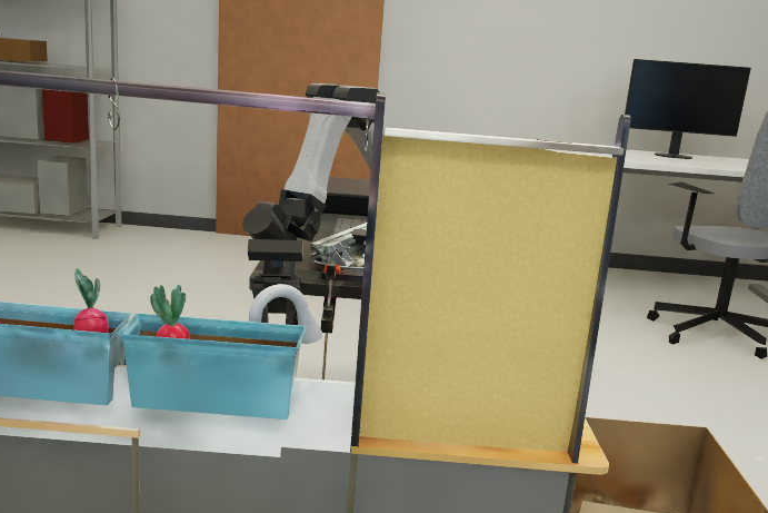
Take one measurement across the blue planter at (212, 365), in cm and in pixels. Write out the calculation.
Actual size ≈ 24.7 cm
Edge pixels: (125, 359), (296, 372)
Size in the image = √((296 - 125)² + (372 - 359)²) = 171 px
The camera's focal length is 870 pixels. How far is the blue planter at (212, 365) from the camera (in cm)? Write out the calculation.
Distance from the camera = focal length × actual size / size in the image = 870 × 24.7 / 171 = 125.7 cm
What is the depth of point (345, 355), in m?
3.441
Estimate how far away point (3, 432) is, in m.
1.337
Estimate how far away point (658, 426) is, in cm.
201.9
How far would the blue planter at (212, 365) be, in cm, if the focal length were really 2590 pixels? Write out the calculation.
Distance from the camera = focal length × actual size / size in the image = 2590 × 24.7 / 171 = 374.1 cm
